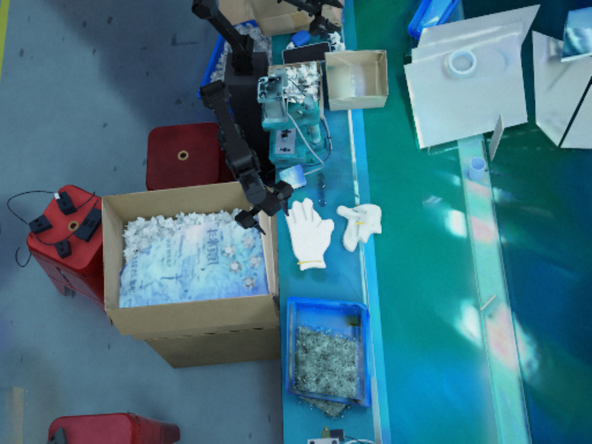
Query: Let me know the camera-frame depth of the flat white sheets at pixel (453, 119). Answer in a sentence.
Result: The camera sees the flat white sheets at pixel (453, 119) at a depth of 8.4 feet.
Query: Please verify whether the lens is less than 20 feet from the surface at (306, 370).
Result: Yes.
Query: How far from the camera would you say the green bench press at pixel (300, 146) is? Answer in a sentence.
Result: In camera coordinates, the green bench press at pixel (300, 146) has a depth of 8.5 feet.
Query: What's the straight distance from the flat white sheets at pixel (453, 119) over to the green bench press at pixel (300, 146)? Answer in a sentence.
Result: The estimated distance from the green bench press at pixel (300, 146) to the flat white sheets at pixel (453, 119) is 1.7 feet.
